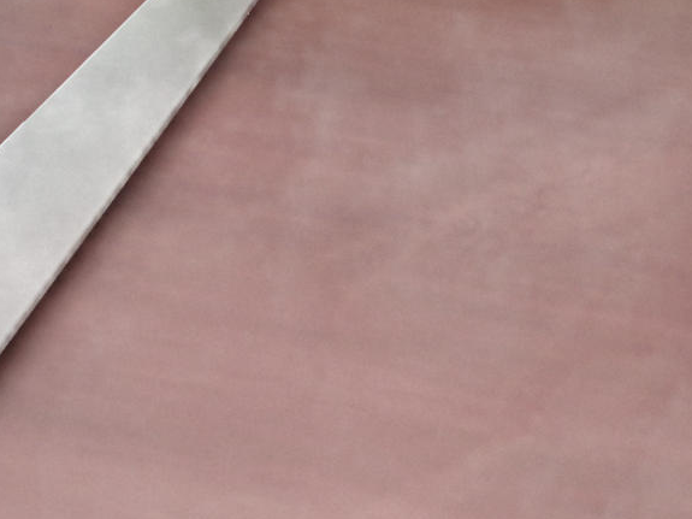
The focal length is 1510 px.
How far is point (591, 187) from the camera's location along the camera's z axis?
202 millimetres

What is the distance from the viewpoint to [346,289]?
0.605 ft

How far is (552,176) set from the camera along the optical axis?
0.665ft

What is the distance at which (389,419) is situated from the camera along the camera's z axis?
171 mm

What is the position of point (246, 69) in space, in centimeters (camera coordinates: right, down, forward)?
(-1.4, -2.7, 21.3)

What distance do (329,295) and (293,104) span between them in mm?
36

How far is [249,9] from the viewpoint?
0.220 meters

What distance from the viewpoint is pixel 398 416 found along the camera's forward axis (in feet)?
0.562

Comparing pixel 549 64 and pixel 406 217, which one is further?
pixel 549 64

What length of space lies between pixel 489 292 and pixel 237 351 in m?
0.033

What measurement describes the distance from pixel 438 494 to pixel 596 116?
7.1 centimetres

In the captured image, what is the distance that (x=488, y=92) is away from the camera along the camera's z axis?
21.4 cm

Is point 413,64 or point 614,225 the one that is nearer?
point 614,225

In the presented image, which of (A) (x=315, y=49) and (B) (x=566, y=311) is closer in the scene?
(B) (x=566, y=311)

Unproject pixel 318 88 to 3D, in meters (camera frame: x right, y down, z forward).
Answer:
(-0.004, -0.024, 0.212)

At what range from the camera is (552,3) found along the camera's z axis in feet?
0.758
